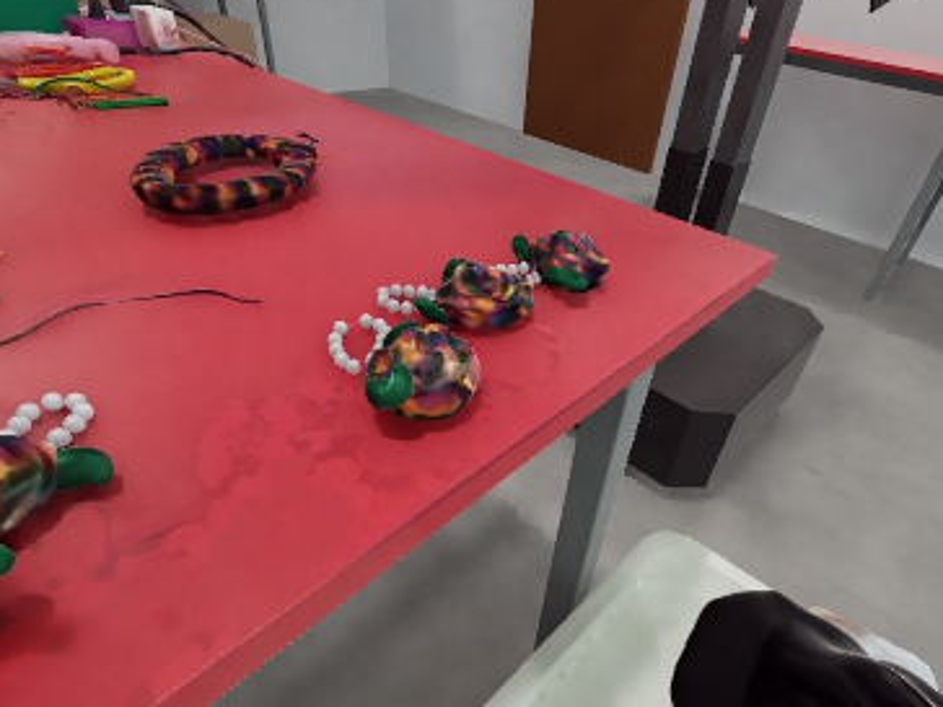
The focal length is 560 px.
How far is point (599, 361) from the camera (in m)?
0.293
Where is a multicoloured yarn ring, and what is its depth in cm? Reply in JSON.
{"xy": [195, 200], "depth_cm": 35.7}
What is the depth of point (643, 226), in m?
0.449
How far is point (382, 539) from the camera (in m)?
0.194
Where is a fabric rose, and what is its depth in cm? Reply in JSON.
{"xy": [439, 371], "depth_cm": 23.2}
